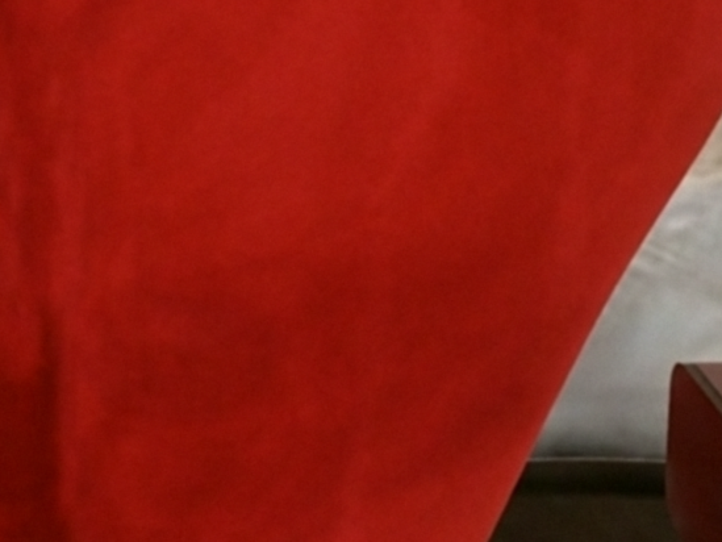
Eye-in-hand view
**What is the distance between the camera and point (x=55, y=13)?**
approx. 87 millimeters

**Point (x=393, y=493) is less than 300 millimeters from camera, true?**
yes

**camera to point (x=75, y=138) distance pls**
approx. 92 millimeters

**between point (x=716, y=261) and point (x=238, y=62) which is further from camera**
point (x=716, y=261)

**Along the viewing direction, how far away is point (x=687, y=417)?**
approx. 141 millimeters

